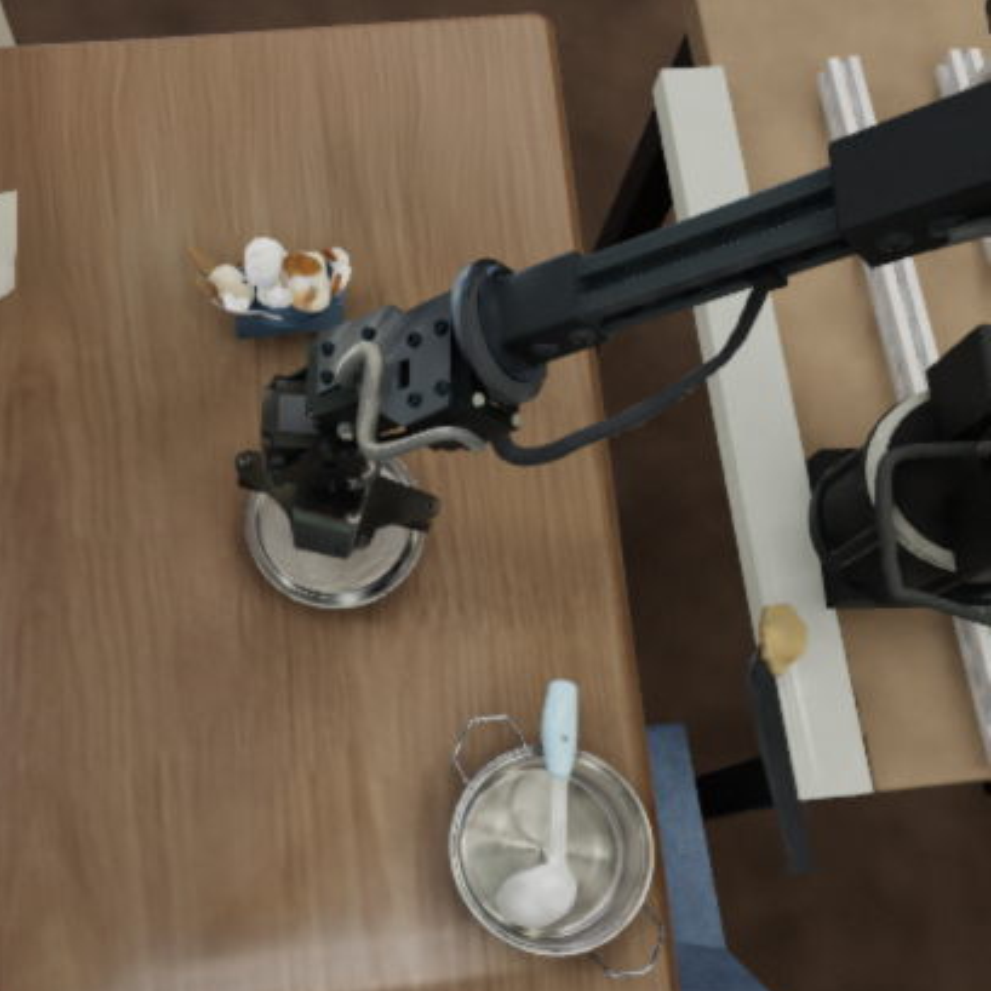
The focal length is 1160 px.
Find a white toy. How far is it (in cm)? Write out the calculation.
Pixel: (311, 284)
Edges: (204, 269), (342, 288)
Span in pixels = sqrt((342 - 204)**2 + (288 - 269)**2) = 139 px
Real span ~ 7.7 cm
Distance = focal length * real span / span in pixels = 1160 * 7.7 / 139 = 64.3 cm
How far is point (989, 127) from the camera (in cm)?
29.6
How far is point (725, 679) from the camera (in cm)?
133.1
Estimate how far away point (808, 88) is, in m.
0.747
